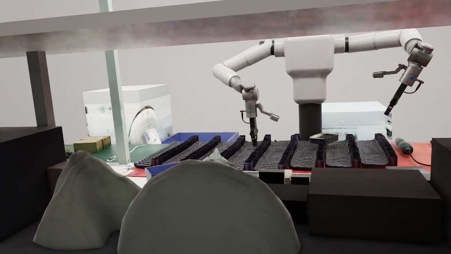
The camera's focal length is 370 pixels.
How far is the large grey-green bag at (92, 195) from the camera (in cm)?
98.9
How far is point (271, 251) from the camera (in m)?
0.81
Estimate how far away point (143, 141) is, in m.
2.36
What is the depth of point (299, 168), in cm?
149.3
